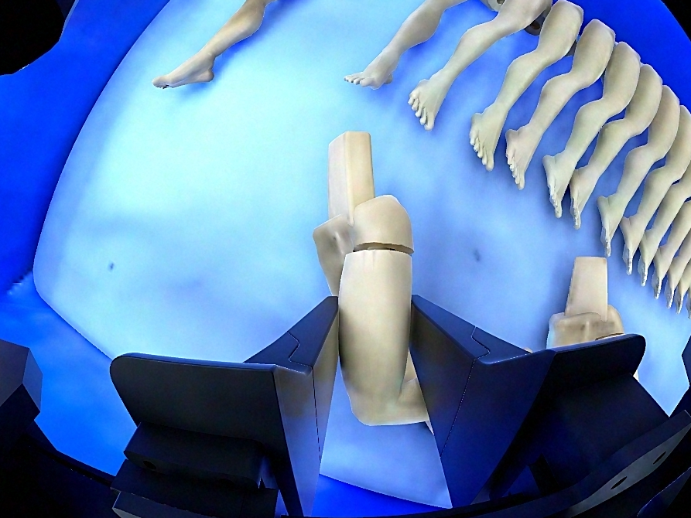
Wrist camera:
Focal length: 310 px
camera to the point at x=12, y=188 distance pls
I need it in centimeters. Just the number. 12.2
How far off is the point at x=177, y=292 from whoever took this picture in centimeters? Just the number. 15.8
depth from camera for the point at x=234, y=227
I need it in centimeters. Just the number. 16.0
